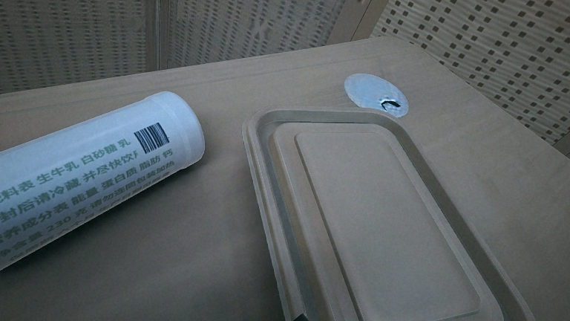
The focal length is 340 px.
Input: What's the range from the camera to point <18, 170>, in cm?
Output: 15.7
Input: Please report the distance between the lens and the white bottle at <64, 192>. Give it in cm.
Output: 16.5
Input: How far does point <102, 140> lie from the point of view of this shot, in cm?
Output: 18.1
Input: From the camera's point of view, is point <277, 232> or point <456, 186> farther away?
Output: point <456, 186>
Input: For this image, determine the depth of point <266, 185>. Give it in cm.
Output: 17.7
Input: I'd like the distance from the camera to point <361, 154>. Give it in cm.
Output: 21.0
